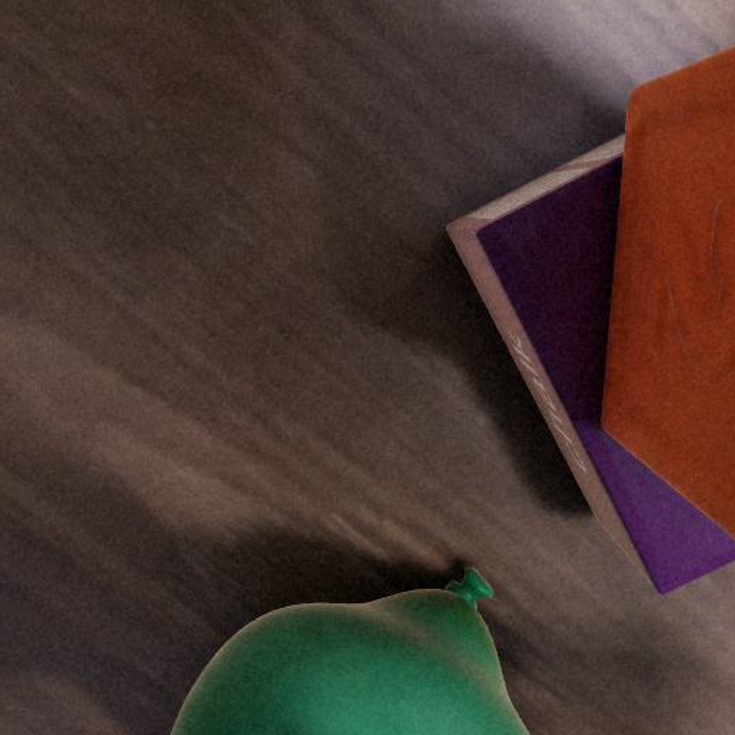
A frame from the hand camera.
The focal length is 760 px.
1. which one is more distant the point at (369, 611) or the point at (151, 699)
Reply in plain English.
Checking the point at (369, 611) against the point at (151, 699), the farther from the camera turns out to be the point at (151, 699).
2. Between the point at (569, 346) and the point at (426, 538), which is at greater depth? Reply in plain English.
In terms of distance to the camera, between the point at (569, 346) and the point at (426, 538) the larger belongs to the point at (426, 538).
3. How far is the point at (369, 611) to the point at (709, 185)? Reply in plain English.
From the point at (369, 611) to the point at (709, 185) it is 9.1 centimeters.
